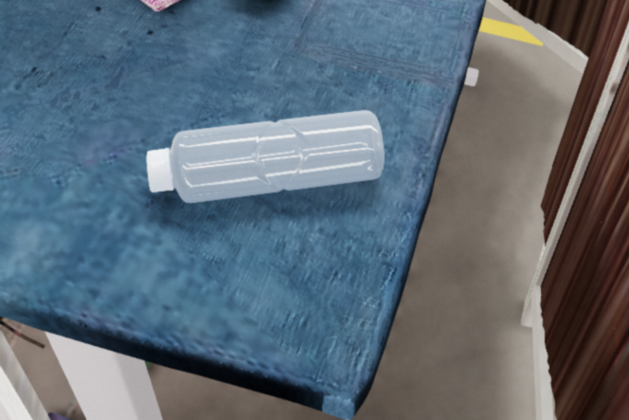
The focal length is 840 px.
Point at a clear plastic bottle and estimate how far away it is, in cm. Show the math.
Location: (266, 154)
Endpoints: (170, 169), (382, 142)
Apparent span = √((382 − 170)² + (169 − 142)²) = 214 px
Real span ≈ 15.8 cm
Depth = focal length × real span ÷ apparent span = 840 × 15.8 ÷ 214 = 62.0 cm
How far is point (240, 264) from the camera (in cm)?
61.9
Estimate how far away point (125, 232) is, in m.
0.632
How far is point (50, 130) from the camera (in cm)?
69.5
